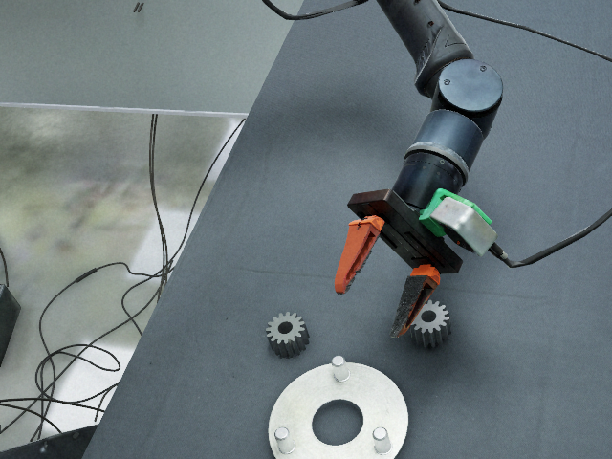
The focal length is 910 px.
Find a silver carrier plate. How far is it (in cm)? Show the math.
Position in the image: (294, 443)
Edge pixels: (273, 407), (407, 407)
Size in the image = 407 − 273 = 134 px
Physical size ≈ 13.3 cm
Distance from the camera = focal length × physical size ÷ size in the image = 910 × 13.3 ÷ 134 = 90.3 cm
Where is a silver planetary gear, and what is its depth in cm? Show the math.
Position in the image: (427, 326)
Edge pixels: (422, 342), (445, 308)
Size in the image = √((445 − 422)² + (342 − 308)²) = 41 px
Physical size ≈ 4.2 cm
Distance from the camera = focal length × physical size ÷ size in the image = 910 × 4.2 ÷ 41 = 93.2 cm
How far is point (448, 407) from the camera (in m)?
0.871
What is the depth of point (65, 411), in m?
2.079
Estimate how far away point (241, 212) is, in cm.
110.9
